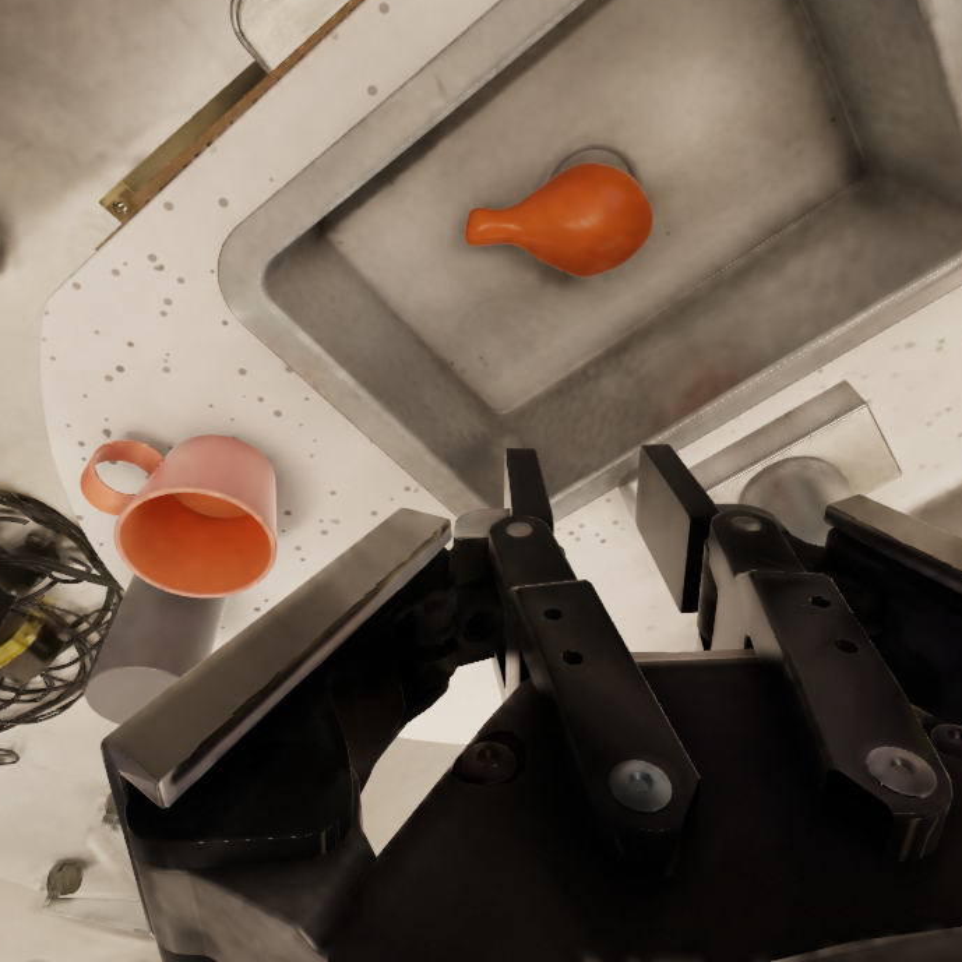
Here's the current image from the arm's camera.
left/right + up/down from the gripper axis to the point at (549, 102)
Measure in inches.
right 0.3 and up 3.5
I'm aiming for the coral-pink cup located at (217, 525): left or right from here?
left
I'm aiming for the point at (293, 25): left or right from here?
left
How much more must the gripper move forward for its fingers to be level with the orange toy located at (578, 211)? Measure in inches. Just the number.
5.8
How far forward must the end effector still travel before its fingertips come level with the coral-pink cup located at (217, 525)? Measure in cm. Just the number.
12.3
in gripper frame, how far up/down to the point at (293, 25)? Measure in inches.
up 4.8
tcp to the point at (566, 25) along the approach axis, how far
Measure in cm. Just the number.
15.6
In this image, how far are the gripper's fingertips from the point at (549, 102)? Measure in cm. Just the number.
18.5
